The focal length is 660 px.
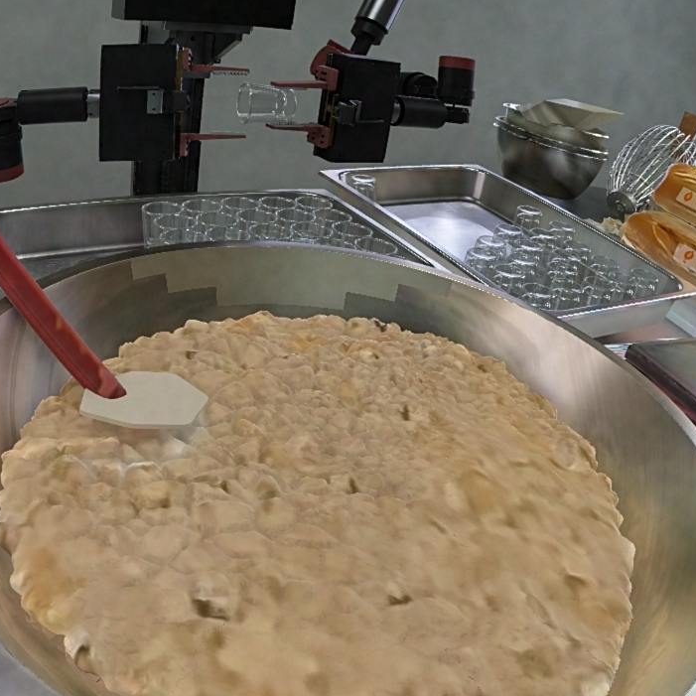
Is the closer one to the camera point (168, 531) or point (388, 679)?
point (388, 679)

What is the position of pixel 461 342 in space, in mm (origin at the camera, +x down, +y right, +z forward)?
(-6, 91, 526)

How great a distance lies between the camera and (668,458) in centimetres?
38.4

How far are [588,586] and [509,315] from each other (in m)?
0.245

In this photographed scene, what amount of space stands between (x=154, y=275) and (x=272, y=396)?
144mm

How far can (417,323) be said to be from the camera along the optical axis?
0.537 meters

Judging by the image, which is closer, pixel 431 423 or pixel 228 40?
pixel 431 423

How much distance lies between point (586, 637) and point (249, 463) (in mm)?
200

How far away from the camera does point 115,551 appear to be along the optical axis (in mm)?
281

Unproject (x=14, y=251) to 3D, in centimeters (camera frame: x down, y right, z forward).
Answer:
(-12.7, -40.5, 73.1)

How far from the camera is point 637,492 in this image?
1.289ft

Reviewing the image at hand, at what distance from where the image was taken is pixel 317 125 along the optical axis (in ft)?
2.628

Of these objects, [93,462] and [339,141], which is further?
[339,141]

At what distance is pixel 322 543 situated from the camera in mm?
308

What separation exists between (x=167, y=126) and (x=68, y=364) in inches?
17.48

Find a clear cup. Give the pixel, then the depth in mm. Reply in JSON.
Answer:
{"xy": [262, 99], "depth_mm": 724}

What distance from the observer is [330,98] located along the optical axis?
0.791 metres

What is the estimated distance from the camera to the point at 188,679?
22.4 cm
